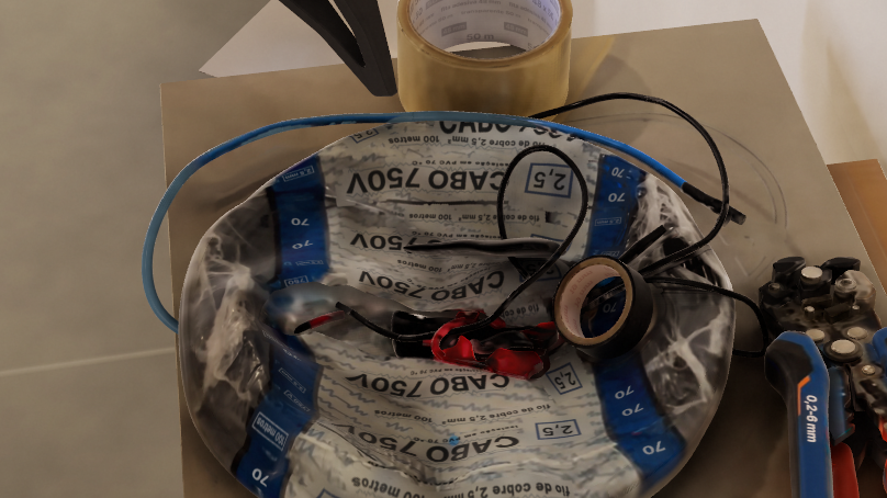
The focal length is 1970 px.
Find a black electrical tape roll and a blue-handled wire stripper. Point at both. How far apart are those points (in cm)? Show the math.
Black electrical tape roll: pixel (565, 297), depth ≈ 86.0 cm
Blue-handled wire stripper: pixel (883, 361), depth ≈ 84.3 cm
Gap in the image plane ≈ 13.8 cm
Depth gap = 86.0 - 84.3 = 1.7 cm
Distance = √(gap in the image plane² + depth gap²) = √(13.8² + 1.7²) = 13.9 cm
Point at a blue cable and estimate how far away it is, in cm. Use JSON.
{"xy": [159, 217], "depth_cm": 87.8}
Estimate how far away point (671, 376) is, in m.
0.831
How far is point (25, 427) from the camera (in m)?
1.466
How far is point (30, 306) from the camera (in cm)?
156.0
